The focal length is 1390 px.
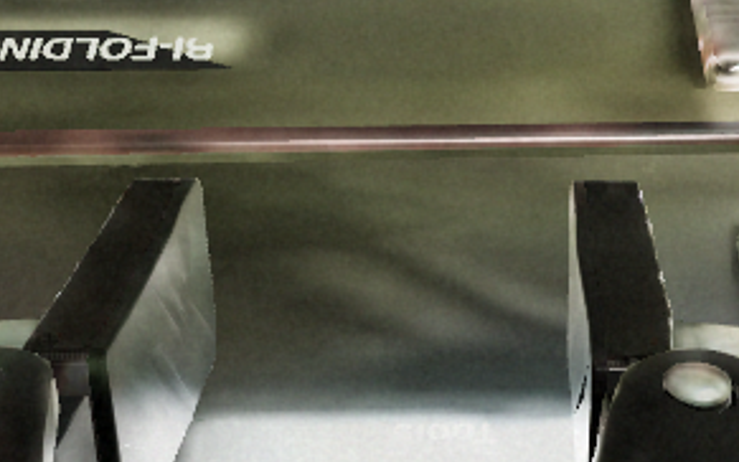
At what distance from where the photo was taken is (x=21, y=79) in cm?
25.7

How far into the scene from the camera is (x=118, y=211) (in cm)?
13.8

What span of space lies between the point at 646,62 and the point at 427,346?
81mm

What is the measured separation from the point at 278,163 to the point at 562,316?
2.18 inches

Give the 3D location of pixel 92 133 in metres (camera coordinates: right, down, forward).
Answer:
(-0.048, -0.017, 0.247)

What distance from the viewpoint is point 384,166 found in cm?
22.5

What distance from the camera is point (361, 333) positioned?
7.93 inches

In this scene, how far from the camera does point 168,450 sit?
0.438 feet

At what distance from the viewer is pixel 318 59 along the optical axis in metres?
0.26

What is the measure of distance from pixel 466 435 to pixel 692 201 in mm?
56

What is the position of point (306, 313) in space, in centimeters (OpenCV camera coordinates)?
(-0.9, 1.2, 20.5)

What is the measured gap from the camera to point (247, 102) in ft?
0.82

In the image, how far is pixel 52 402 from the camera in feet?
0.34

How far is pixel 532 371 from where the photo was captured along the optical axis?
7.65 inches

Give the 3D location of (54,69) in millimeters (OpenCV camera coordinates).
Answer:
(-57, -29, 258)
